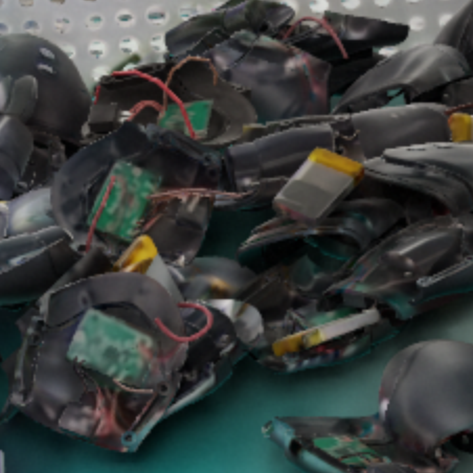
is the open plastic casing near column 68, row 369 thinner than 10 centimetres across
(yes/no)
Yes
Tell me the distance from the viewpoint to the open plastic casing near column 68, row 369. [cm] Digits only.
110.6
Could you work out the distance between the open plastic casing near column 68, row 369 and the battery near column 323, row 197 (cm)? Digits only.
11.2
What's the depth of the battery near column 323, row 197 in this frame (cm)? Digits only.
115.5
